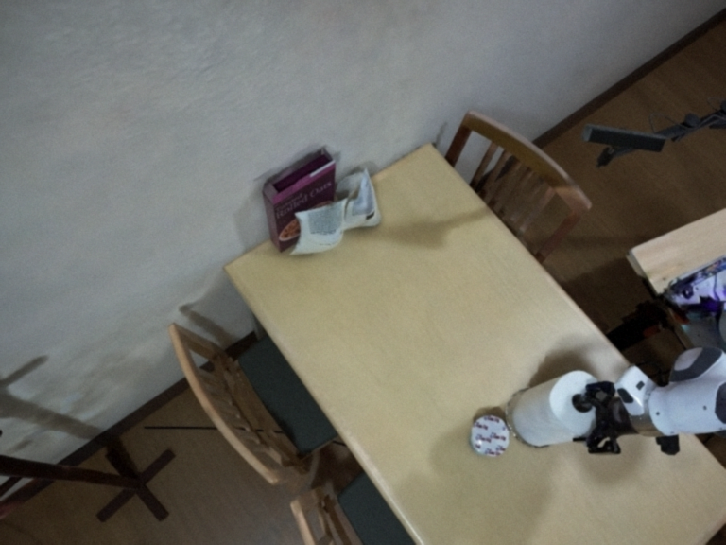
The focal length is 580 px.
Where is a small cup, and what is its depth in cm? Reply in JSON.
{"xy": [492, 433], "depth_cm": 141.1}
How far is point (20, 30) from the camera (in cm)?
72.8
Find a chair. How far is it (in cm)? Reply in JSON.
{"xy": [286, 392], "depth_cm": 179.5}
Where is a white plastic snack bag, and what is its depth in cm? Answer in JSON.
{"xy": [362, 209], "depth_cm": 158.2}
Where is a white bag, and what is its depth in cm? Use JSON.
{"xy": [322, 237], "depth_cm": 154.3}
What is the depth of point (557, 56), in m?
2.06
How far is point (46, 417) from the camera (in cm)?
163.8
